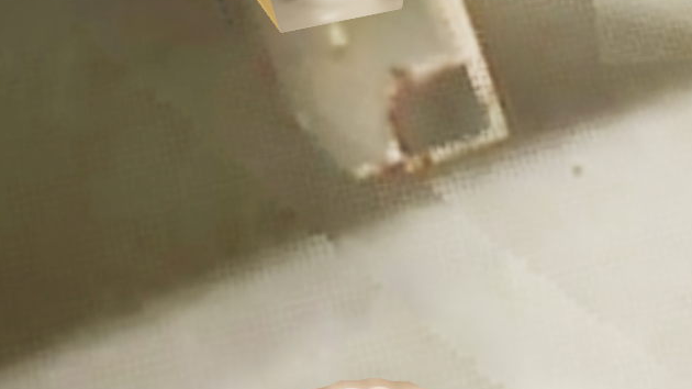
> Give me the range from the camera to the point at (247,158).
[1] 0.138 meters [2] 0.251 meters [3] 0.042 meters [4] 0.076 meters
1
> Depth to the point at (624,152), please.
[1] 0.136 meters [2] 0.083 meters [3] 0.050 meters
1
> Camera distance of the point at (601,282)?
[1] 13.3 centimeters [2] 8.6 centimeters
1
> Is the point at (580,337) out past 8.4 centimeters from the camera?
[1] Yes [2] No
1
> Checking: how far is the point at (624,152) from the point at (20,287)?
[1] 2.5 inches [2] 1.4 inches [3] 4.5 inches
3
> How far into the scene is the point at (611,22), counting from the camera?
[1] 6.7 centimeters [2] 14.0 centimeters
2
